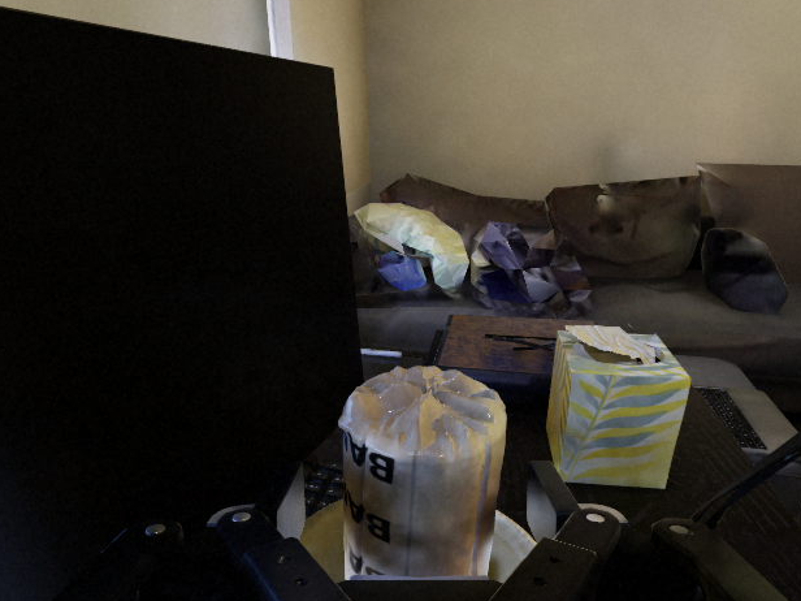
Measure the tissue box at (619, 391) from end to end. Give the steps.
Actual span ≈ 16.2 cm
Endpoints: (608, 485), (626, 333)
Span in the image = √((626 - 608)² + (485 - 333)²) = 153 px
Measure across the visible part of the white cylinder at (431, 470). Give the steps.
Actual span ≈ 4.6 cm
Endpoints: (343, 473), (501, 469)
Span in the image = √((501 - 343)² + (473 - 469)²) = 158 px
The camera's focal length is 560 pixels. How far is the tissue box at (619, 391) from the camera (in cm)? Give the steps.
Distance from the camera = focal length · actual span / span in the image = 560 · 16.2 / 153 = 59.3 cm
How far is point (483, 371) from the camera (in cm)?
75.0
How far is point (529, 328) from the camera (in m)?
0.872
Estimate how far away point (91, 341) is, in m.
0.274
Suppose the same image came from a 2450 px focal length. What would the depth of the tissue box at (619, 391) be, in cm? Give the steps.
Distance from the camera = focal length · actual span / span in the image = 2450 · 16.2 / 153 = 259.4 cm
